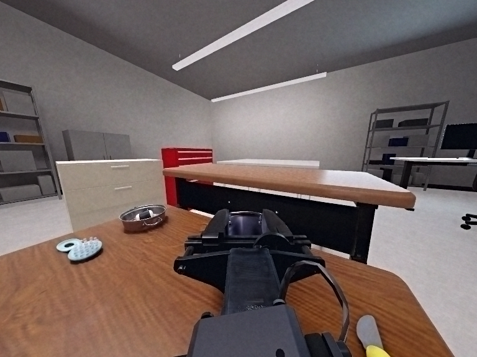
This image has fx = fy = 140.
<question>Gripper frame: the shallow pot @ column 133, row 225's up/down offset from the tool axis, in mm?</question>
<answer>down by 97</answer>
<question>Could you estimate how far the light blue brush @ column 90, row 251 is from the fingertips of the gripper, in mm?</question>
<answer>297</answer>
<question>need to line the fingers up with the shallow pot @ column 133, row 225, which way, left or right?</question>
<answer>left</answer>
<question>How far past the fingertips, in the pointing direction, is the shallow pot @ column 133, row 225, in mm?</question>
<answer>143</answer>
